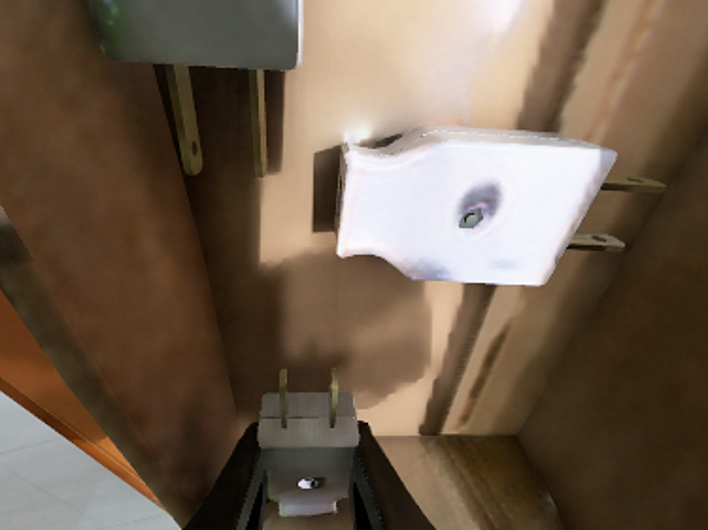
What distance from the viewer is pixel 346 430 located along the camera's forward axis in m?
0.08

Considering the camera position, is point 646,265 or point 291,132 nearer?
point 291,132

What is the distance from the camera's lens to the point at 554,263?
0.07 m

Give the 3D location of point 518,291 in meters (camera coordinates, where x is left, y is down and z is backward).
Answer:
(-0.044, 0.008, -0.092)

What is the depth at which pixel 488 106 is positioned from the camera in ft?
0.21

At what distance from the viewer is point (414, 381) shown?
0.359ft

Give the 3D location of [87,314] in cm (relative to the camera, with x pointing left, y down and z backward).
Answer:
(3.5, 0.6, -3.6)

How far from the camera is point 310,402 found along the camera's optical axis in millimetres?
87

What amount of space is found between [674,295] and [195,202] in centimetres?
10.8

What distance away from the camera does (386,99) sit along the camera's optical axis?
6.2cm

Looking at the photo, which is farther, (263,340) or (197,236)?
(263,340)

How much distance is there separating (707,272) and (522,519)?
9.1cm

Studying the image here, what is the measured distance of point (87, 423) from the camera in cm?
13.1

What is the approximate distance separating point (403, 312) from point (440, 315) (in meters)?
0.01

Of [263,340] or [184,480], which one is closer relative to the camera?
[184,480]

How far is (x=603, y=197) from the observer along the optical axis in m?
0.08

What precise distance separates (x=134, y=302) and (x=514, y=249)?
0.07 meters
